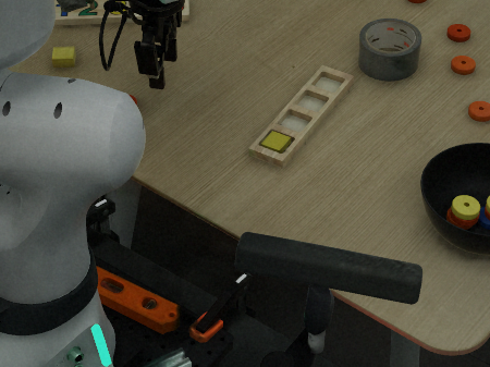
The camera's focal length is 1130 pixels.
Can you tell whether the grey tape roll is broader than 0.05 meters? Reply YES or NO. YES.
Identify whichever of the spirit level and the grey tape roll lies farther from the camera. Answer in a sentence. The grey tape roll sits farther back.
